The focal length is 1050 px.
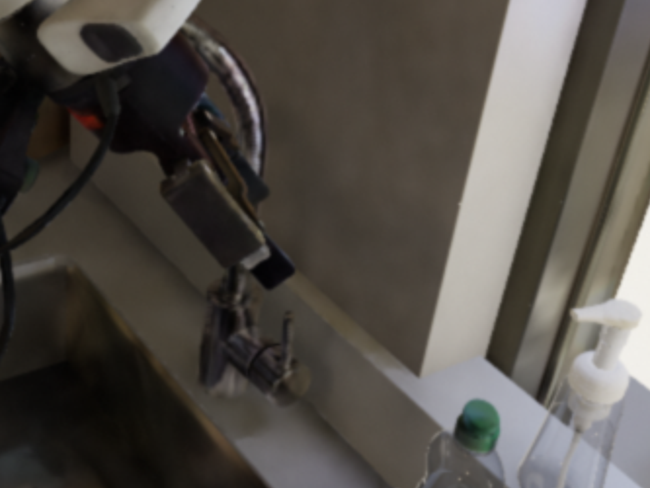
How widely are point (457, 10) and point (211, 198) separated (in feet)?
1.028

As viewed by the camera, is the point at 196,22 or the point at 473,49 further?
the point at 196,22

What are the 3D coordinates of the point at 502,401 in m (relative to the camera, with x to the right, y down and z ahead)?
(0.154, 0.136, 0.905)

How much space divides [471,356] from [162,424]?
0.341 metres

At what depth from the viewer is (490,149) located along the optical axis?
2.659 ft

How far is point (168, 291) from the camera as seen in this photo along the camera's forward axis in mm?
1150

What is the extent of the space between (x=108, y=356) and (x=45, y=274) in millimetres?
122

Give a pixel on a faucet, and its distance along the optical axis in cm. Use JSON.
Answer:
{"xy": [227, 364], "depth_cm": 98.8}

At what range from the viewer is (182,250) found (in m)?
1.173

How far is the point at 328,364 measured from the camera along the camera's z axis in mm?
982

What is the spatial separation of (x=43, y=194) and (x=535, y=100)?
0.696m

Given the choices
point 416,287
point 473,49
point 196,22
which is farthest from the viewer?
point 416,287

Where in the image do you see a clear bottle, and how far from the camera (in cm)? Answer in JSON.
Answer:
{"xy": [568, 434], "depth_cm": 74.7}

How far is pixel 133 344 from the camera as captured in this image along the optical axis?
3.596 feet

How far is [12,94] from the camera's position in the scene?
57.2 cm

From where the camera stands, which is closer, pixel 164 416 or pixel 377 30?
pixel 377 30

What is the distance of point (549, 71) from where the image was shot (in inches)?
31.70

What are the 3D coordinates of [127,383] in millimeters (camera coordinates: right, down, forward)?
(-215, 152, 1134)

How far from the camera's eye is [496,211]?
0.857 meters
